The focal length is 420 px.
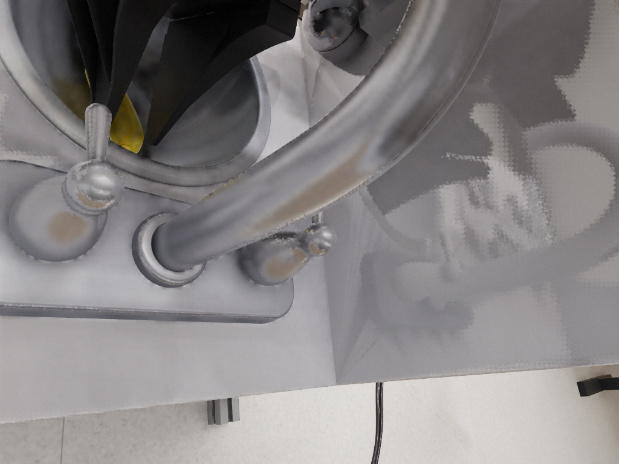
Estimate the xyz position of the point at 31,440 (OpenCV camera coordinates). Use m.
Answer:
(-0.339, 0.254, 0.513)

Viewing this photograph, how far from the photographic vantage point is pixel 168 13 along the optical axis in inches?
10.04

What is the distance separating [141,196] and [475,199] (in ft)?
0.529

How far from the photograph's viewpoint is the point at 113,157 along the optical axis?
193 mm

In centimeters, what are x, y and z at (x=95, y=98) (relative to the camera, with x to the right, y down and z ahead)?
(-12.2, -7.6, 24.2)

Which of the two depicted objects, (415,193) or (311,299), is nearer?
(415,193)

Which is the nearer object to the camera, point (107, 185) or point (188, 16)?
point (107, 185)

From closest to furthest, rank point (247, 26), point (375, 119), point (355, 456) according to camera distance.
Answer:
1. point (375, 119)
2. point (247, 26)
3. point (355, 456)

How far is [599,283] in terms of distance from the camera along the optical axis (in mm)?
171

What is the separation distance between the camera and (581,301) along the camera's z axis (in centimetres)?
17.4

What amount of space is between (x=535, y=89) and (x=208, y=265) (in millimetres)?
178

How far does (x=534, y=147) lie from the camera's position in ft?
0.651

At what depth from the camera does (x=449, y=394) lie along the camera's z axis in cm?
123.3

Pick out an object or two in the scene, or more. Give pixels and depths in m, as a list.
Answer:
- tap spout (291, 190): 0.125 m
- tap knob (60, 231): 0.132 m

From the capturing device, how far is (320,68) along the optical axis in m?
0.318

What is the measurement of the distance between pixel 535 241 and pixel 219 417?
1.971 ft

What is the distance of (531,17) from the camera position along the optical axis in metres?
0.210

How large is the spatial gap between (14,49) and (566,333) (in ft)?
0.849
